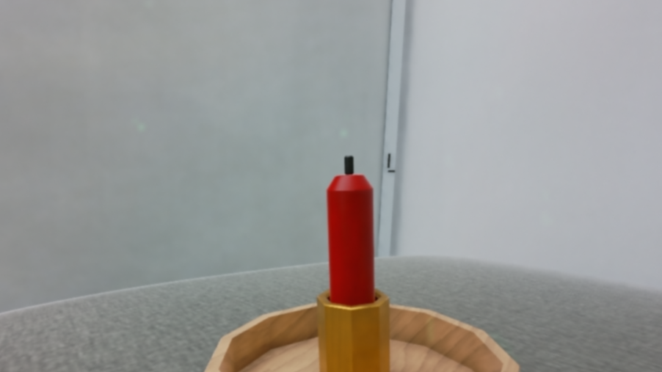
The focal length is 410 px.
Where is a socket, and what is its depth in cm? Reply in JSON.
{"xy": [357, 342], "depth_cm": 8.7}
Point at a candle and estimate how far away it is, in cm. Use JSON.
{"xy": [357, 231], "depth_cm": 8.6}
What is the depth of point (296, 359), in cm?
11.4
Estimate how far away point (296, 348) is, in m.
0.120
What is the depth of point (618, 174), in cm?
47.4
